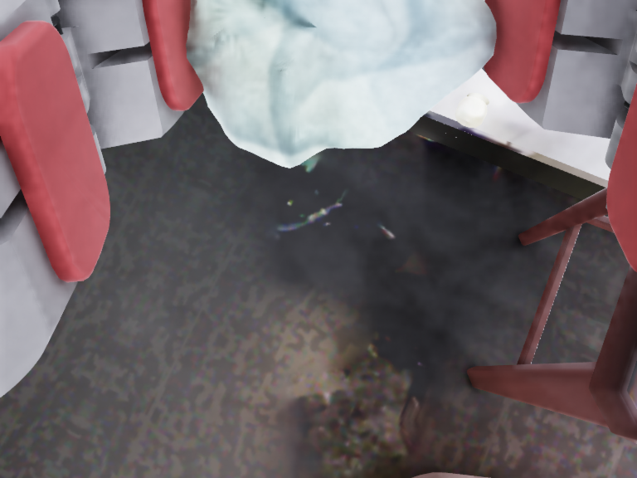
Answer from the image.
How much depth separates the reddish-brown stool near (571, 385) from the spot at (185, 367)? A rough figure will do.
0.41 metres.
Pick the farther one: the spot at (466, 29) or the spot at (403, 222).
The spot at (403, 222).
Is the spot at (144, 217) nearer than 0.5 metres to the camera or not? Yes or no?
No.
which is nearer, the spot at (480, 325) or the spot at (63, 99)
The spot at (63, 99).
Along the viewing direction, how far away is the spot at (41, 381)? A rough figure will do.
0.96 metres.
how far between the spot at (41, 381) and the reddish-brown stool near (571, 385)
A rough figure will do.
0.82 metres.
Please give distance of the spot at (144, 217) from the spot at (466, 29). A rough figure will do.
0.95 metres.
